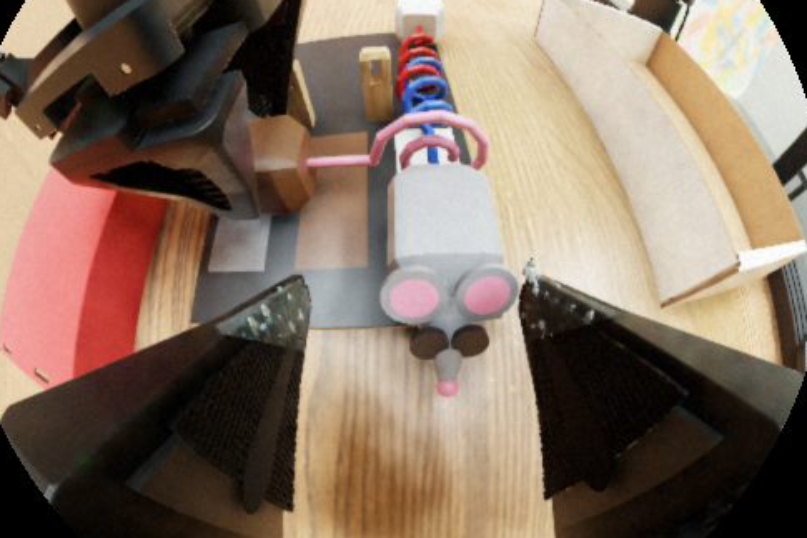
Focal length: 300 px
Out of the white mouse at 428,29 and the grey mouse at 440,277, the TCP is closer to the grey mouse.
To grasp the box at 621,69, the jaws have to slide right.
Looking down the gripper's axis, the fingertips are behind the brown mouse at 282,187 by 51 mm.
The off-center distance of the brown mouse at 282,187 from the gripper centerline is 53 mm to the left.
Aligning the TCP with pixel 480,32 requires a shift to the right.
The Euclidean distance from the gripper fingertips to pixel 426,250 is 15 mm.
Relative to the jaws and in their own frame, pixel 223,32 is 48 mm to the left, 72 mm up and 8 mm forward.
